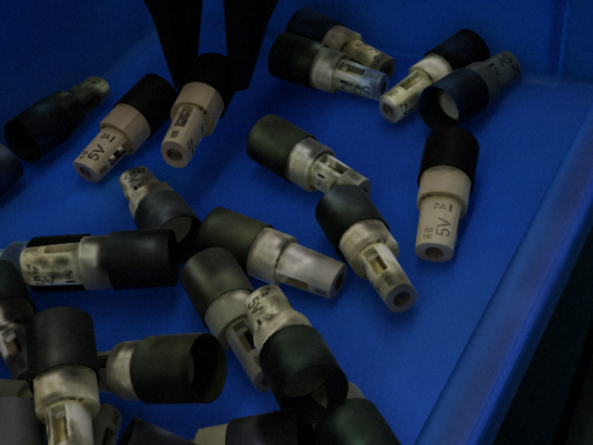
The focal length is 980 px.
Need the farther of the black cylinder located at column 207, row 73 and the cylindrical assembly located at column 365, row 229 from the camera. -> The black cylinder.
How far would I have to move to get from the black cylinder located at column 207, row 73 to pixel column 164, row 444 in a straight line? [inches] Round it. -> 7 inches.
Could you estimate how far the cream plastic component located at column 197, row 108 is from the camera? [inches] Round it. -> 16 inches.
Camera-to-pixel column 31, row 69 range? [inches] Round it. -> 18 inches.
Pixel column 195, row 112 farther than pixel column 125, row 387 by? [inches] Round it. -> 4 inches.
